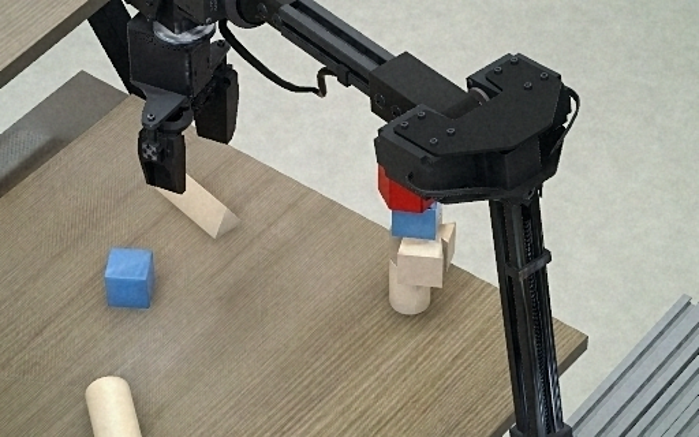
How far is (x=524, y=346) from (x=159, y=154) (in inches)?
11.66

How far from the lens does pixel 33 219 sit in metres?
1.758

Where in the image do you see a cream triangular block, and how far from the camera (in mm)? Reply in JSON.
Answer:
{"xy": [200, 210], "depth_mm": 1749}

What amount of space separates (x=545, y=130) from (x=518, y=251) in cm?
7.6

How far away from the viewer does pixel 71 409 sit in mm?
1624

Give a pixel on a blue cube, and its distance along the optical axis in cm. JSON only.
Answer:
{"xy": [130, 288], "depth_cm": 167.8}

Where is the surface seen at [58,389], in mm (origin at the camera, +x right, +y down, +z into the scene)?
(-202, 119, 1637)

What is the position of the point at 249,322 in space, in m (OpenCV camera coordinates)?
(-0.071, 0.074, 1.680)

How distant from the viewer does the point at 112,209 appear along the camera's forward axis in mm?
1765

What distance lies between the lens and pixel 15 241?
174.2 cm

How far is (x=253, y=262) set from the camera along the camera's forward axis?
1.723m

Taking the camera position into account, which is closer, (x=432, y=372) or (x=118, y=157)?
(x=432, y=372)

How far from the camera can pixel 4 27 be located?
169.9 cm

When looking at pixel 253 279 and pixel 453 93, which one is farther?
pixel 253 279

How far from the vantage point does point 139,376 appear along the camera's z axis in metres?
1.645

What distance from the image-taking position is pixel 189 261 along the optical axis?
5.659 feet

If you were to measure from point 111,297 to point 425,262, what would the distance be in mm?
233

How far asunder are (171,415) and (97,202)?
0.221 m

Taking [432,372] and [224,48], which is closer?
[224,48]
